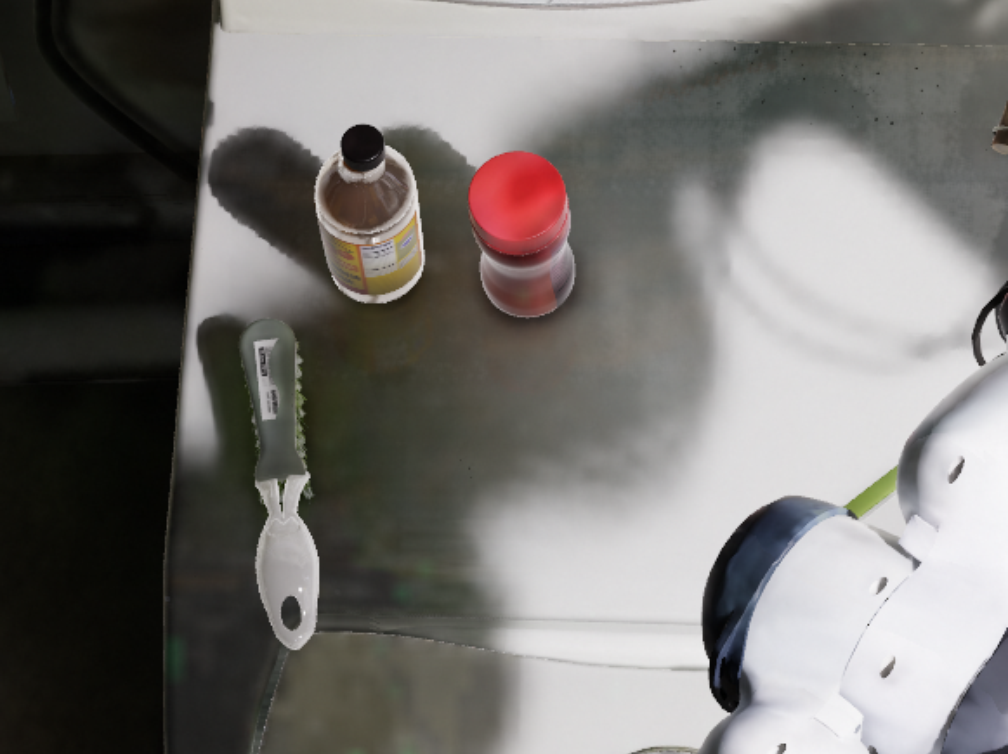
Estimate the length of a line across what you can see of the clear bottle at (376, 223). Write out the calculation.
Real size ≈ 6.6 cm
Edges: (321, 230), (419, 219)
Size in pixels = √((419 − 321)² + (230 − 219)²) = 99 px
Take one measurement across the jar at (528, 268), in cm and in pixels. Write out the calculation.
Real size ≈ 6.4 cm
Edges: (480, 276), (574, 261)
Size in pixels = √((574 − 480)² + (276 − 261)²) = 95 px
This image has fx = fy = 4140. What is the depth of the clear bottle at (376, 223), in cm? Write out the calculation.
Distance = focal length × real size ÷ size in pixels = 4140 × 6.6 ÷ 99 = 276.0 cm
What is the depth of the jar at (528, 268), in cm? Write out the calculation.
Distance = focal length × real size ÷ size in pixels = 4140 × 6.4 ÷ 95 = 278.9 cm
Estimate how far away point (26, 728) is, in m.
3.672
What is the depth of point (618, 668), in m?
2.712
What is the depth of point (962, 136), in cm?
283.6
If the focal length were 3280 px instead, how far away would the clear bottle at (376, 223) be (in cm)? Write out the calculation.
Distance = focal length × real size ÷ size in pixels = 3280 × 6.6 ÷ 99 = 218.7 cm
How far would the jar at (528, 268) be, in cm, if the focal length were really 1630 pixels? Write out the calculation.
Distance = focal length × real size ÷ size in pixels = 1630 × 6.4 ÷ 95 = 109.8 cm
